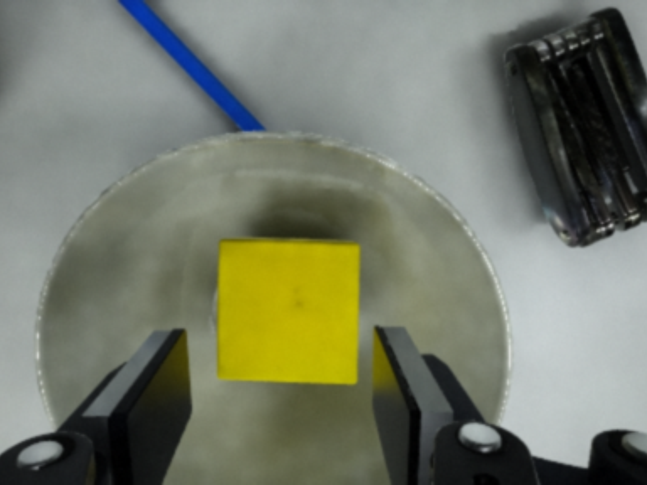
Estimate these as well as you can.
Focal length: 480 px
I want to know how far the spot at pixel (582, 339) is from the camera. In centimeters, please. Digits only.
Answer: 24.1
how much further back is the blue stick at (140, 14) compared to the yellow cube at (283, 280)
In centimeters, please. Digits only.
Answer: 3.6
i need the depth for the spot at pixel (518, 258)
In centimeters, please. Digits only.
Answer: 23.3
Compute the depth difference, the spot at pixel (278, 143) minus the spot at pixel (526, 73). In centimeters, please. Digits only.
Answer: -5.4
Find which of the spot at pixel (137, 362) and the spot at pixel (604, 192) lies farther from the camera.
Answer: spot at pixel (604, 192)
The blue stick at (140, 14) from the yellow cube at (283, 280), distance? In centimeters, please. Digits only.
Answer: 13.3
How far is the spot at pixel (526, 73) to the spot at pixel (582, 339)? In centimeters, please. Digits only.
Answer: 13.4
